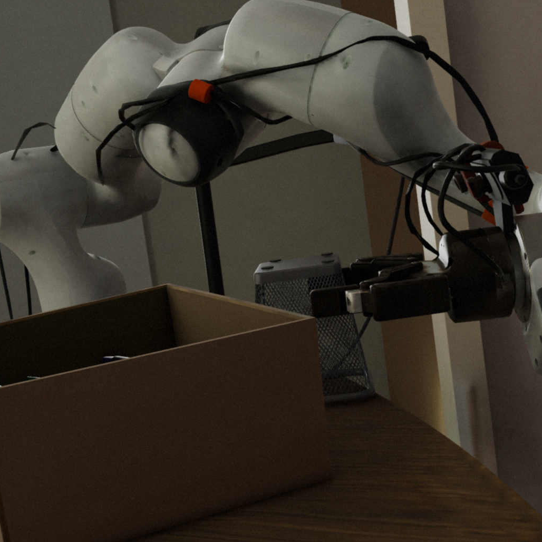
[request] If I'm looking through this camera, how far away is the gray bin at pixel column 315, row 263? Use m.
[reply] Maybe 0.783 metres.
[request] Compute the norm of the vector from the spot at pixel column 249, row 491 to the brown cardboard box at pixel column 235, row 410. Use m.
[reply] About 0.051 metres apart.
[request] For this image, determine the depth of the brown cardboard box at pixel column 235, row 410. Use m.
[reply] I'd estimate 0.568 metres.
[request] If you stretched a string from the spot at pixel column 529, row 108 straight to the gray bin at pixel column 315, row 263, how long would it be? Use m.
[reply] Looks like 1.454 metres.
